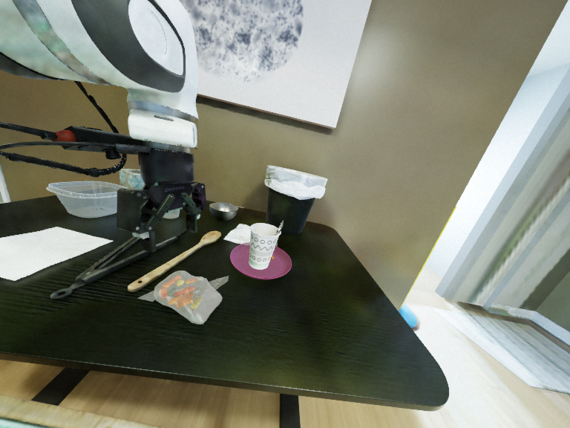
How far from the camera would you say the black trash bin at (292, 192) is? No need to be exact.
Approx. 65 centimetres
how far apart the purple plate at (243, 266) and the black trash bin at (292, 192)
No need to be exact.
Approx. 33 centimetres
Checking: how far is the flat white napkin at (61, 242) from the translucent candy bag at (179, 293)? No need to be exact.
Approx. 37 centimetres
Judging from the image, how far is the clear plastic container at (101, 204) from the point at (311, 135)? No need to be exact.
Approx. 90 centimetres
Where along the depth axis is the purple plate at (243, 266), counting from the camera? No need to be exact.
Approx. 48 centimetres
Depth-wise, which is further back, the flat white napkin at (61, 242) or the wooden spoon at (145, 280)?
The flat white napkin
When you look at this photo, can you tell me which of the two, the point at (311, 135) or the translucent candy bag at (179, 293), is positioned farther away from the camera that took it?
The point at (311, 135)
